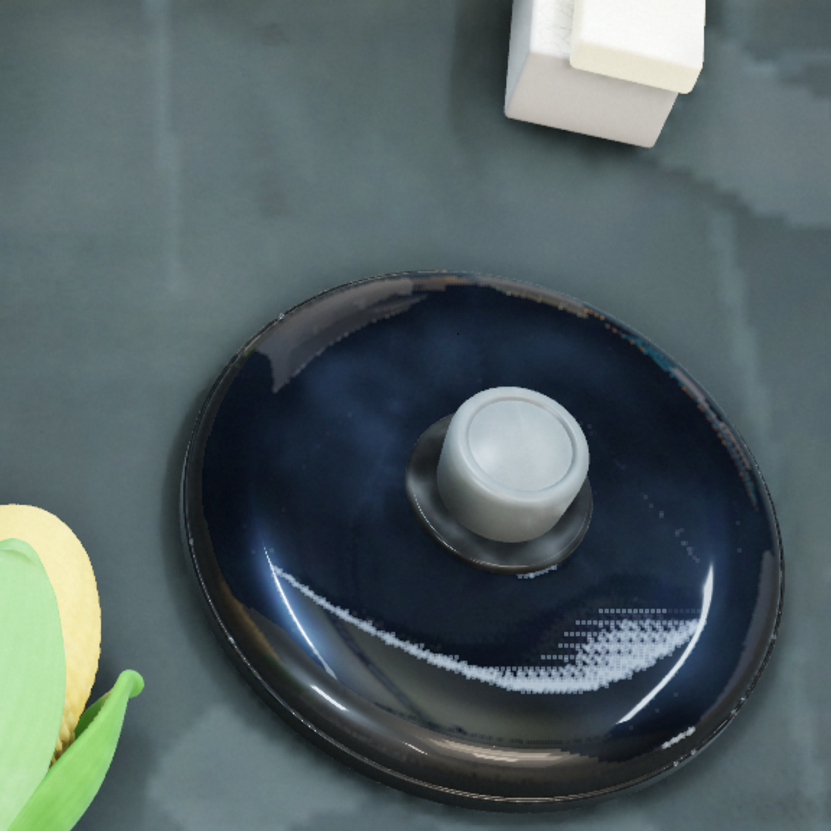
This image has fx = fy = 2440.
- For a two-finger grasp, how wide is the black round lid at (x=436, y=569)?
- 11.2 cm
- Find the depth of the black round lid at (x=436, y=569).
- 42.9 cm
